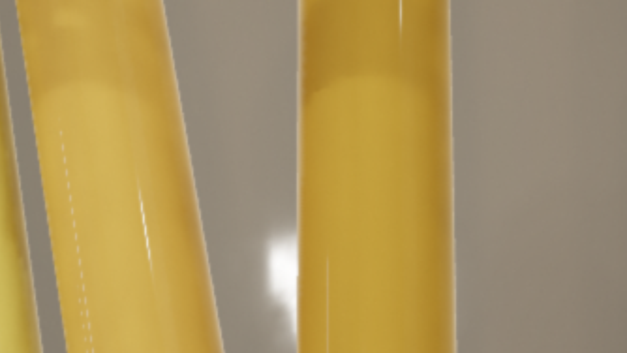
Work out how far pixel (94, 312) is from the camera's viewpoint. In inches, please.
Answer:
Its depth is about 9.6 in.
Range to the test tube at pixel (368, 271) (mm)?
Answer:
Estimated at 235 mm.
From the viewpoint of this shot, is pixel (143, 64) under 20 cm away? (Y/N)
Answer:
N
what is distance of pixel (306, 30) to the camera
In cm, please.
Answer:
Roughly 24.4 cm from the viewpoint.
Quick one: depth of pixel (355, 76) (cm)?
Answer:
Approximately 23.7 cm.
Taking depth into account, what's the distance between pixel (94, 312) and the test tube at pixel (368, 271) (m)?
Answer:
It's about 0.049 m.
